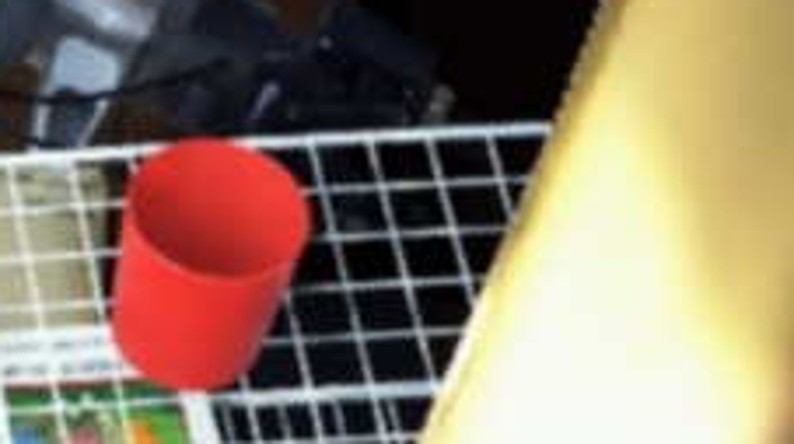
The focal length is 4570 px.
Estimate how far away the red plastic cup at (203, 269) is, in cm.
189.4
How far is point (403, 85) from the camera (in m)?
2.222
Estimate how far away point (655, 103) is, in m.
1.358
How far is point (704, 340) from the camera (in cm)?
135.0
